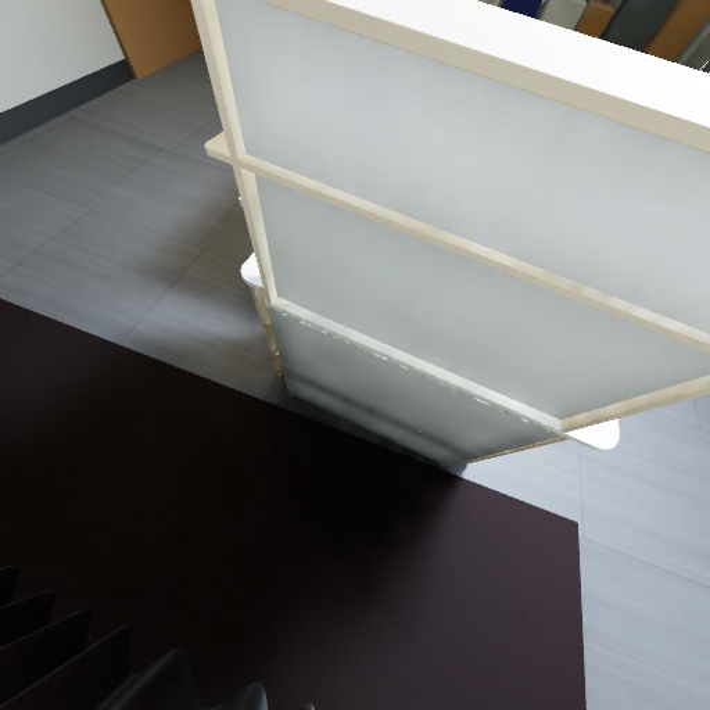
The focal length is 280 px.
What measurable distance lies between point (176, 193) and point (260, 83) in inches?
62.91

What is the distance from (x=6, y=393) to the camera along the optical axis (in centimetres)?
92.8

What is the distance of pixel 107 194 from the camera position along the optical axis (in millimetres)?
1409

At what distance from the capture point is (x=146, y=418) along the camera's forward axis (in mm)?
946

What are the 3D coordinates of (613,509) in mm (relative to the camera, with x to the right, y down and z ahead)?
(929, 555, 1003)

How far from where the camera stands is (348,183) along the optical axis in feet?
1.01

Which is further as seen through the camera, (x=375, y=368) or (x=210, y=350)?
(x=210, y=350)

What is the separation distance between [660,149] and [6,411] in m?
1.55

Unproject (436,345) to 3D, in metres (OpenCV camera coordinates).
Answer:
(0.141, -0.016, 0.486)

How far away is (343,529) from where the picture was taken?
2.850ft

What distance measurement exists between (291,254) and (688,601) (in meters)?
1.58

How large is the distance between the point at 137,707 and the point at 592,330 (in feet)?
3.23

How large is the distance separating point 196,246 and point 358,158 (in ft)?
4.36

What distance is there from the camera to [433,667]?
748mm

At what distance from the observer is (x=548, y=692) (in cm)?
75.4

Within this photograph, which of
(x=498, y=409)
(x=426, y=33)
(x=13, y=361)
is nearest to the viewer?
(x=426, y=33)

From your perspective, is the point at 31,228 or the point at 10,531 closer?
the point at 10,531

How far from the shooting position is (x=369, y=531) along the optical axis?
0.87m

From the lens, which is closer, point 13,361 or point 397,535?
point 397,535

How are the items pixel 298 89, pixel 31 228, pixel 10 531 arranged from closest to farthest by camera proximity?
pixel 298 89 < pixel 10 531 < pixel 31 228

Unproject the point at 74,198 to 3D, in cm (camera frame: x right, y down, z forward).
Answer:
(-137.6, -76.4, 136.9)

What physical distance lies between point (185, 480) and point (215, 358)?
432mm

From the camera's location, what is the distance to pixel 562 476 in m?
1.04
